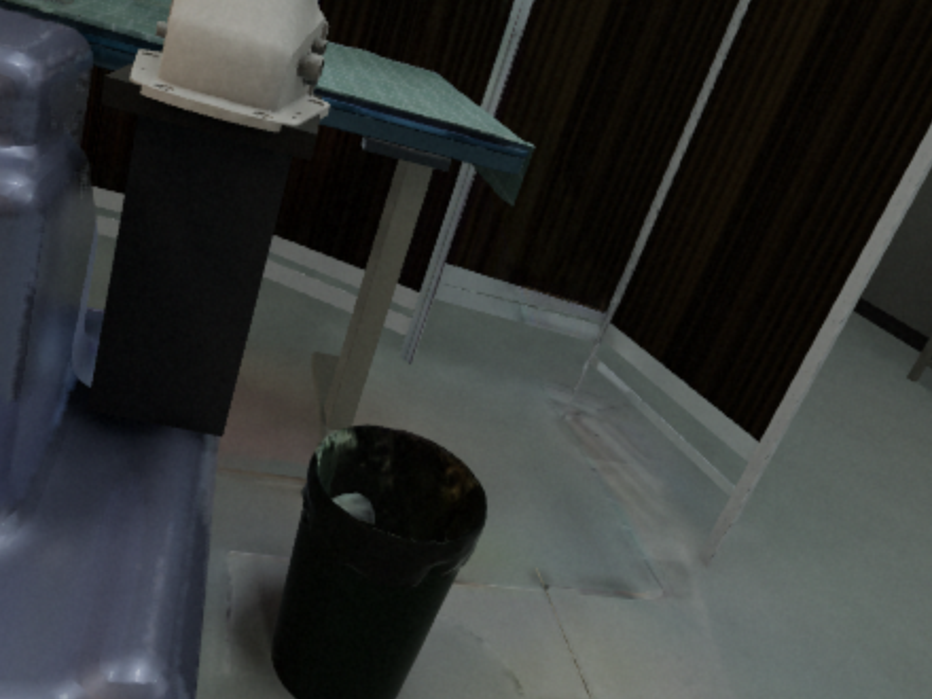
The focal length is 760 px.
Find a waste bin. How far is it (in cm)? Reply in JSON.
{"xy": [365, 644], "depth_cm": 93.7}
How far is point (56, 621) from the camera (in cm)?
57.3
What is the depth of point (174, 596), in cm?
60.9
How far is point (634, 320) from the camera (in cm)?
178.3
